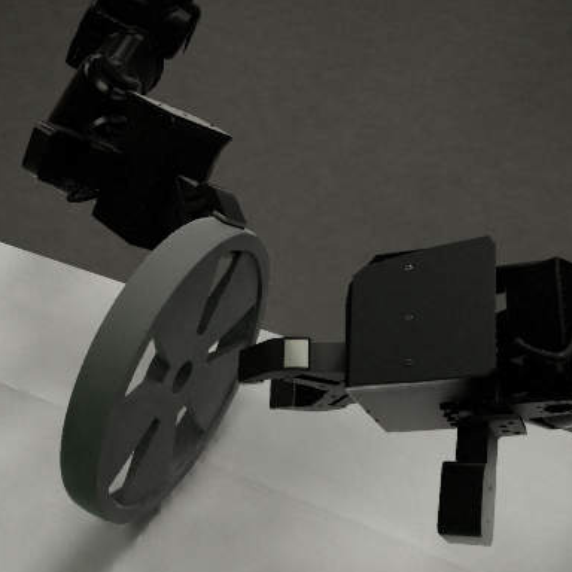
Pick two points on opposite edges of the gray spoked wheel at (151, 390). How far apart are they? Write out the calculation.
True span: about 26.7 cm
Edges: (91, 513), (233, 228)
Apparent span = sqrt((233 - 91)^2 + (513 - 228)^2) = 318 px
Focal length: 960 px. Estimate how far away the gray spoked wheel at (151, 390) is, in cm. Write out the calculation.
Distance = focal length * true span / apparent span = 960 * 26.7 / 318 = 80.6 cm
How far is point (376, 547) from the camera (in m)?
0.916
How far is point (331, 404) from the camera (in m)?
0.714
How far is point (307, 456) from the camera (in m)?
1.001
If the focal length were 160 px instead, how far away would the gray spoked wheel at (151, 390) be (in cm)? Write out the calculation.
Distance = focal length * true span / apparent span = 160 * 26.7 / 318 = 13.4 cm
